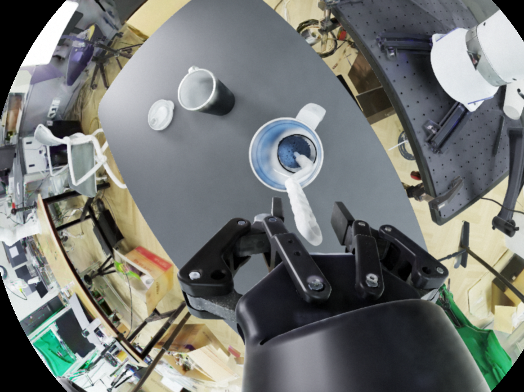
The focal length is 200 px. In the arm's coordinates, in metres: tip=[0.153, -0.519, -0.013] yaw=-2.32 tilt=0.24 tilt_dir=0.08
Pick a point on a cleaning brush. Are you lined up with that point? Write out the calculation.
Cleaning brush: pixel (291, 156)
Spot straight below the gripper: (306, 205)
Offset right in the picture ~ -0.032 m
Offset up in the picture ~ 0.039 m
Picture right, in the arm's axes = (cos(yaw), sin(yaw)) = (cos(-2.32), sin(-2.32)) = (-0.681, -0.732)
Picture up, in the arm's axes = (-sin(yaw), cos(yaw)) = (0.732, -0.681)
Move = offset right * picture right + offset up * picture up = -0.032 * (-0.681, -0.732) + 0.039 * (0.732, -0.681) = (0.050, -0.003) m
Goal = tip + move = (0.153, -0.519) + (0.050, -0.003) = (0.203, -0.522) m
Length of the move = sqrt(0.050**2 + (-0.003)**2) = 0.050 m
Lined up (within 0.02 m)? 0.050 >= 0.02, so no
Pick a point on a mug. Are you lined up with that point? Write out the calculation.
Mug: pixel (216, 101)
Spot straight below the gripper: (306, 205)
Offset right in the picture ~ -0.181 m
Offset up in the picture ~ 0.137 m
Picture right, in the arm's axes = (cos(yaw), sin(yaw)) = (cos(-2.32), sin(-2.32)) = (-0.681, -0.732)
Picture up, in the arm's axes = (-sin(yaw), cos(yaw)) = (0.732, -0.681)
Move = offset right * picture right + offset up * picture up = -0.181 * (-0.681, -0.732) + 0.137 * (0.732, -0.681) = (0.224, 0.039) m
Goal = tip + move = (0.153, -0.519) + (0.224, 0.039) = (0.377, -0.480) m
Length of the move = sqrt(0.224**2 + 0.039**2) = 0.227 m
Lined up (within 0.02 m)? 0.227 >= 0.02, so no
